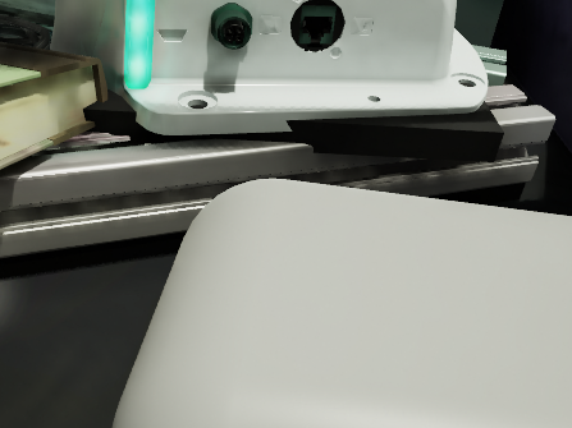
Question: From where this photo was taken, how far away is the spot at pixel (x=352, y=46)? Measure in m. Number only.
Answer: 0.264

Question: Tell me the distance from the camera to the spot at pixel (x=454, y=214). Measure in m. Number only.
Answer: 0.149

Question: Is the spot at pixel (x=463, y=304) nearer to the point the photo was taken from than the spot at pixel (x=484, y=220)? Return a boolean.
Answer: True

